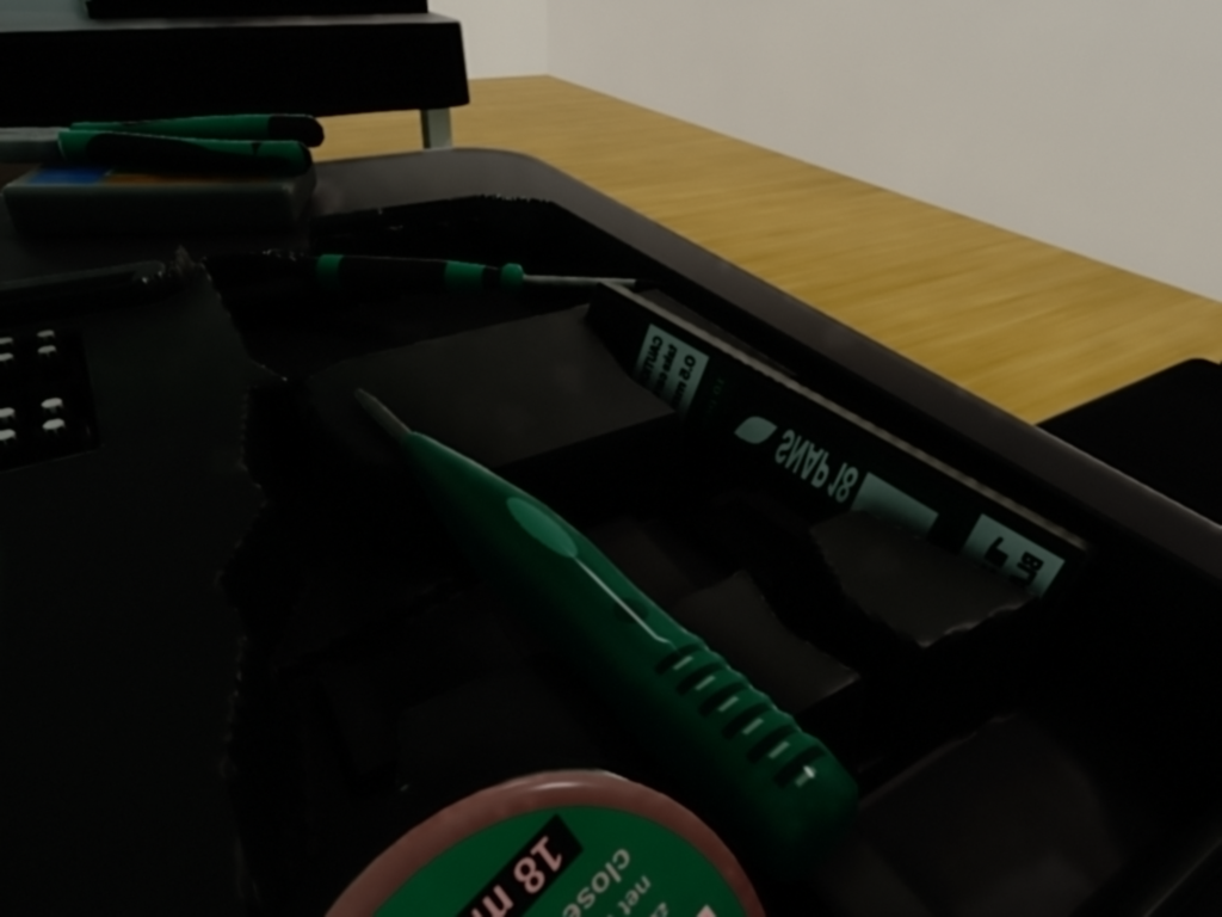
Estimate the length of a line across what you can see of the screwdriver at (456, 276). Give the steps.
Actual size ≈ 12.0 cm
Opposite edges: (294, 270), (669, 286)
Size in the image = √((669 - 294)² + (286 - 270)²) = 375 px
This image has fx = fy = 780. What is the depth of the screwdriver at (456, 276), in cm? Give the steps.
Depth = focal length · actual size / size in the image = 780 · 12.0 / 375 = 25.0 cm
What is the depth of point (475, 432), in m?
0.163
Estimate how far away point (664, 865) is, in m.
0.077
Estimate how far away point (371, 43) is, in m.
1.070
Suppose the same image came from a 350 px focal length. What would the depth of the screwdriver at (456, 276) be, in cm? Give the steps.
Depth = focal length · actual size / size in the image = 350 · 12.0 / 375 = 11.2 cm
